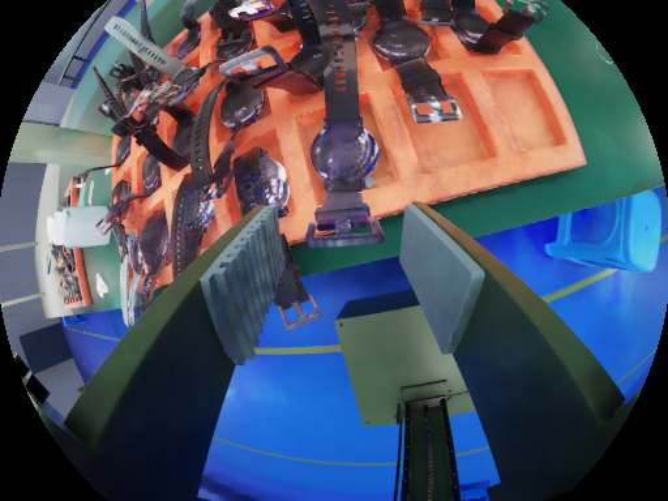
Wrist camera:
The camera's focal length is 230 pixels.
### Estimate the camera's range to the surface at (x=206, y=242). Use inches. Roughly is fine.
Approx. 8 inches

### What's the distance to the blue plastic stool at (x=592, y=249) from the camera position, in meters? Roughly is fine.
Approx. 0.44 meters

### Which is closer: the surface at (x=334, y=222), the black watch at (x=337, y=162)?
The surface at (x=334, y=222)

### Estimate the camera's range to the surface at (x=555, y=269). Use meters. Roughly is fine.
Approx. 0.72 meters

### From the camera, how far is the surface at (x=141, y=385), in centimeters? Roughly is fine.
Approx. 2 centimeters

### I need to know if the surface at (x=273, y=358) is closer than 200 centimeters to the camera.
Yep

